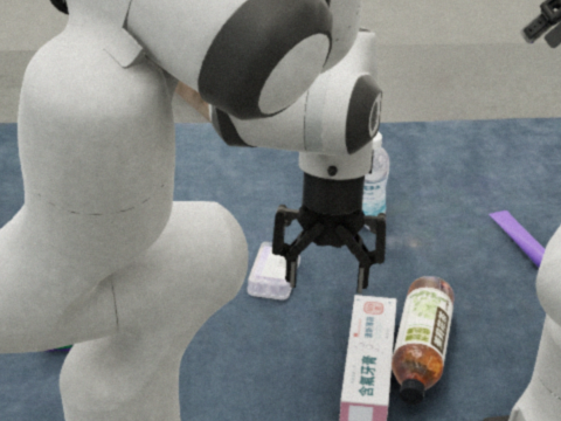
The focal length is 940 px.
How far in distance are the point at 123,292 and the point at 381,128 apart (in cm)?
96.8

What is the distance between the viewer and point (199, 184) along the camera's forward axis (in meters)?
1.582

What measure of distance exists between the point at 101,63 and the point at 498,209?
40.21 inches

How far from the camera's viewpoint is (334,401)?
47.71 inches

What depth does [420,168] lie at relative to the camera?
1620mm

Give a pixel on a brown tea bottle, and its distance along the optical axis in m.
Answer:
[409, 359], 1.186 m

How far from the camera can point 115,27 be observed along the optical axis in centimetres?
63.4

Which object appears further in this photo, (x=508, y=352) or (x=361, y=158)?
(x=508, y=352)

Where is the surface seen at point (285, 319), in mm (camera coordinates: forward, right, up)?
(1329, 9, -151)

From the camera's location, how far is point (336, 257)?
4.701 ft

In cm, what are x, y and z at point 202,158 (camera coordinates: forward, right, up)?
(164.2, -13.2, 9.0)

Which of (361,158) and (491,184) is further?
(491,184)

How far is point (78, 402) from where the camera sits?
3.028 ft

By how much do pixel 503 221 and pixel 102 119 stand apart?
3.242ft

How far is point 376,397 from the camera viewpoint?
1.160 m

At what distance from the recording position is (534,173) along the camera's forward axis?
5.283ft

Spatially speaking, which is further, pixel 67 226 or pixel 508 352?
pixel 508 352

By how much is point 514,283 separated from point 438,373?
25.9cm
